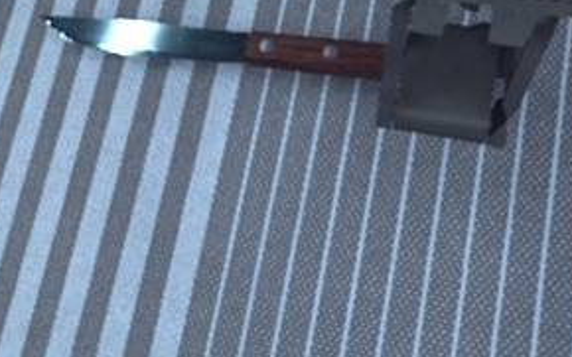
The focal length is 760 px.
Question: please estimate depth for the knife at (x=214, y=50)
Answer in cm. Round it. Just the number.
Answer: 33

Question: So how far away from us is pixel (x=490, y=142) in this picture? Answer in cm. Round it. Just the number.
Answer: 21

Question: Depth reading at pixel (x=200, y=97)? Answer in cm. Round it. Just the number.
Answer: 33

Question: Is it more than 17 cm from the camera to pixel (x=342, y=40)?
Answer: Yes.

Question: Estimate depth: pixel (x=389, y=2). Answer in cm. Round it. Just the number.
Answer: 32

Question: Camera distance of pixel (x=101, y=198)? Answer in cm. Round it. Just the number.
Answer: 33

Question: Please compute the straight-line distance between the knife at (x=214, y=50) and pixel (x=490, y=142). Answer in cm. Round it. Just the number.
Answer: 15

